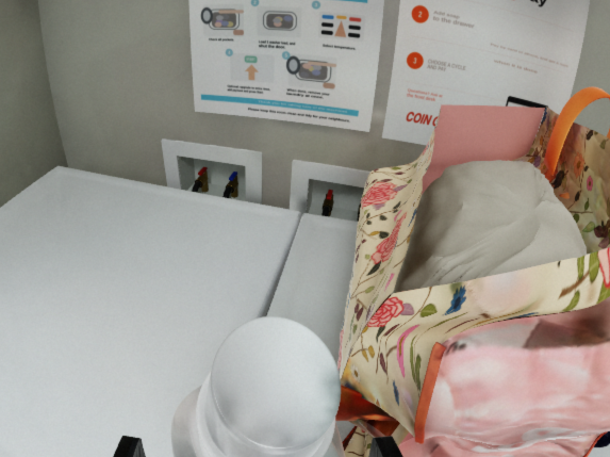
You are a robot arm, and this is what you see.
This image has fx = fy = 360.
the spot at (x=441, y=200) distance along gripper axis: 225 mm.
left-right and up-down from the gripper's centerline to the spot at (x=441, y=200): Right 189 mm; up 78 mm.
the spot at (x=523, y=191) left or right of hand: Right.
